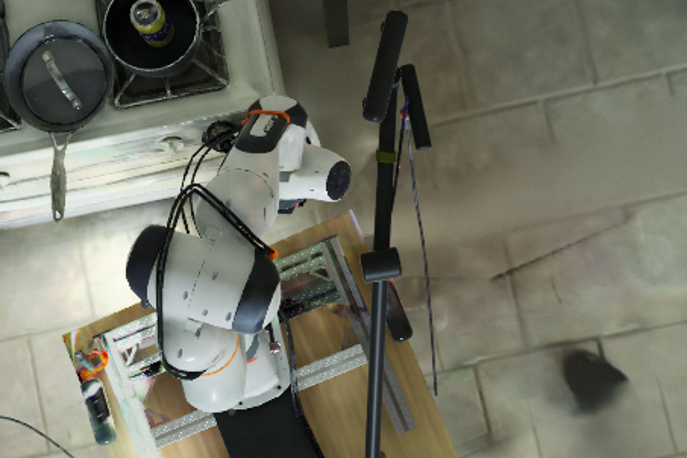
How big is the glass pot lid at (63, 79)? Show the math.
Real size ≈ 16.7 cm
Edges: (63, 36), (63, 125)
Size in the image = 125 - 36 = 89 px
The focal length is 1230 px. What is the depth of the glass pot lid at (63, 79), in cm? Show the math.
Depth = focal length · real size / size in the image = 1230 · 16.7 / 89 = 230.8 cm
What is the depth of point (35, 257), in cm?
317.8
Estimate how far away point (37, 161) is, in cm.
231.0
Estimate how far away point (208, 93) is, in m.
2.25
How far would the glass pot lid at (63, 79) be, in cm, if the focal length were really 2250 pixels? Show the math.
Depth = focal length · real size / size in the image = 2250 · 16.7 / 89 = 422.2 cm
